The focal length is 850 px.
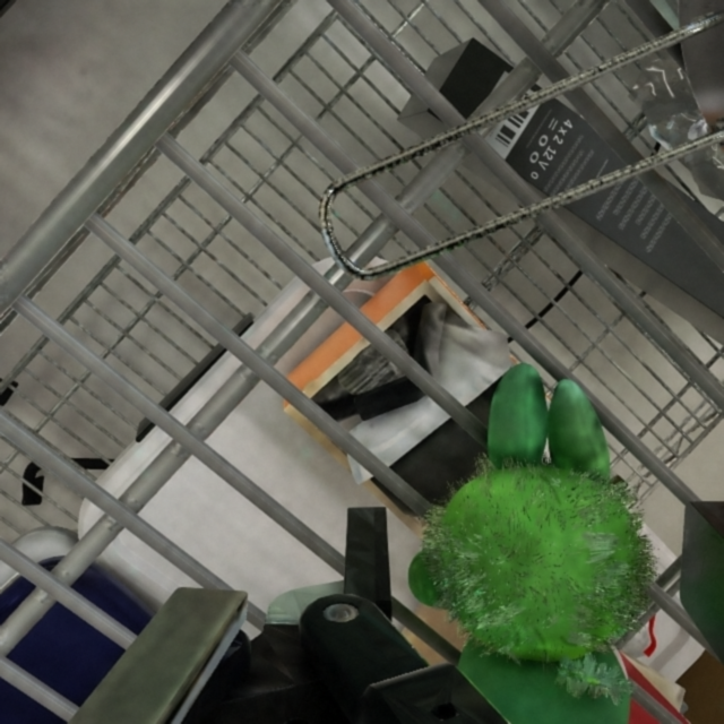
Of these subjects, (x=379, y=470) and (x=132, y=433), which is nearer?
(x=379, y=470)

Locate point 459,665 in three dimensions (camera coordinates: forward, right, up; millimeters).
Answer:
(175, 20, -63)

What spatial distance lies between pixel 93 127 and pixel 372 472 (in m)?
0.736

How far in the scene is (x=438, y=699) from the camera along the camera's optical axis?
93 mm

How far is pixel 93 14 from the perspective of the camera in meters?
0.793

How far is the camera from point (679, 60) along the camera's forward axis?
16.5 cm

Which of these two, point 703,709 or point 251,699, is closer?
point 251,699

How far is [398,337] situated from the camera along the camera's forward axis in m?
0.530

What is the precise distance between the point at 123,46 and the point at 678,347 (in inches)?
29.58

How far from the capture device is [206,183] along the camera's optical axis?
156 mm

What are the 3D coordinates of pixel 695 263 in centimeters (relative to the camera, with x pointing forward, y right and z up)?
(67.7, 26.5, 7.9)

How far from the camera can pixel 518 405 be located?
0.543 feet

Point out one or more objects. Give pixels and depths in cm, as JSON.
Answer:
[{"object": "dark bent bar", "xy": [377, 405], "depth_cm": 53.1}, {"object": "green plush toy", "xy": [576, 545], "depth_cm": 15.3}]

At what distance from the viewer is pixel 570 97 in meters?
0.163

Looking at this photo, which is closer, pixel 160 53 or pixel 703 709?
pixel 160 53

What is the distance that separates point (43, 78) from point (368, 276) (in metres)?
0.770

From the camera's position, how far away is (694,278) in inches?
26.75

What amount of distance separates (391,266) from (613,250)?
602mm
